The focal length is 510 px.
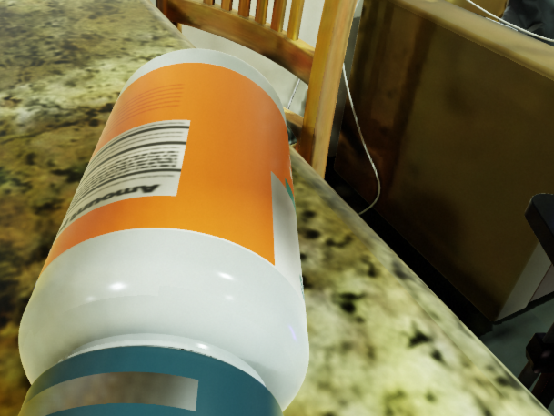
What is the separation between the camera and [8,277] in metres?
0.13

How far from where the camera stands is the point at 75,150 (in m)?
0.18

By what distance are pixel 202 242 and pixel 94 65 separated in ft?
0.61

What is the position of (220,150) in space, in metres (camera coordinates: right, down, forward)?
(-0.011, -0.011, 0.098)

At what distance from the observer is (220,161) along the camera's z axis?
0.10 meters

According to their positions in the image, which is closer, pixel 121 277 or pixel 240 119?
pixel 121 277

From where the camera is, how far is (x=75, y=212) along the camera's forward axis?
9.0cm

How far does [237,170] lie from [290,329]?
0.03 m

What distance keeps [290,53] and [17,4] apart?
0.66 metres

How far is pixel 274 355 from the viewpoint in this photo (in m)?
0.08

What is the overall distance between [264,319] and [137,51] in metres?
0.21

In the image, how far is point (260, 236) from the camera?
0.285 ft

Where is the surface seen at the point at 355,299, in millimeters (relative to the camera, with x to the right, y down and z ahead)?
(20, 24, 138)

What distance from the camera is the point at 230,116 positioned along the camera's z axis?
110 millimetres

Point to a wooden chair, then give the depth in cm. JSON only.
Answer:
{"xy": [323, 86], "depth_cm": 84.1}

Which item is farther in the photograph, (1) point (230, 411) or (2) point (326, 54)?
(2) point (326, 54)

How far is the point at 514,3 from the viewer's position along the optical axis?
1398 mm
